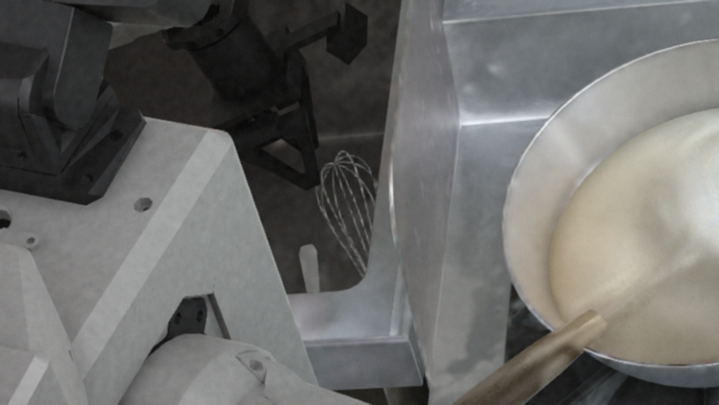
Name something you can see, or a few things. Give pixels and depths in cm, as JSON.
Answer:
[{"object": "steel whisk", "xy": [321, 192], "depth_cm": 248.6}]

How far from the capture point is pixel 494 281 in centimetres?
196.8

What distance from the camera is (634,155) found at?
6.363 feet

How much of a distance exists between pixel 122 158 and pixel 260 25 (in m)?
1.12

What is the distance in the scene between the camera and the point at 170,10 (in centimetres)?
131.8

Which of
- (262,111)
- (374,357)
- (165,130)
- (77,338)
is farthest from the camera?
(262,111)

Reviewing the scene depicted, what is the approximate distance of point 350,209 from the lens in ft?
7.94

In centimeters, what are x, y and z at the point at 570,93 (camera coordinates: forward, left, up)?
(205.5, -16.0, 8.3)

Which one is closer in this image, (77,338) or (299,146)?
(77,338)

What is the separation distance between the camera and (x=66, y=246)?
1.33 metres

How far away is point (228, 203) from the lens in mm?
1382

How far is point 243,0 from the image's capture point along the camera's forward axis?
6.913 ft

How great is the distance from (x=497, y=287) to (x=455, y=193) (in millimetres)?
105

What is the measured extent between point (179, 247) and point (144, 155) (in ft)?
0.18

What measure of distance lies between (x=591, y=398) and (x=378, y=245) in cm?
21.4

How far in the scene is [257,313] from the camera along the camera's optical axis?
143.0 centimetres

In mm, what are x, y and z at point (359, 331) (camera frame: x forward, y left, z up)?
(1919, 0, -91)

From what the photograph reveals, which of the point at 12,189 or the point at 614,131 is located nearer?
the point at 12,189
